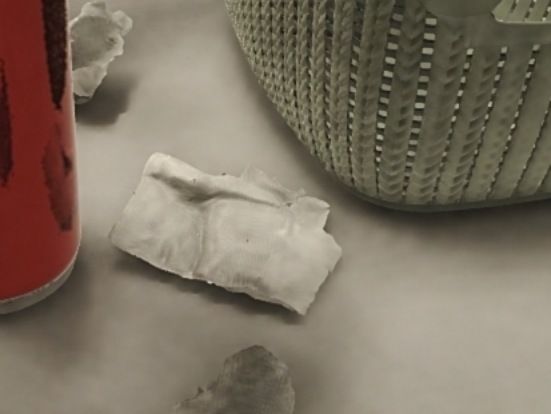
Which sits further from the lens, the surface at 256,366 or the surface at 356,377? -> The surface at 356,377.
How long would a straight line from the surface at 379,283 to the folded white tissue seen at 162,226 be? -> 7.1 cm.
Could you work out the distance between the green basket seen at 456,58 and the surface at 200,378? -> 11.9 cm.
What distance is the green basket seen at 456,58 from the camera at? -> 29.2 cm.
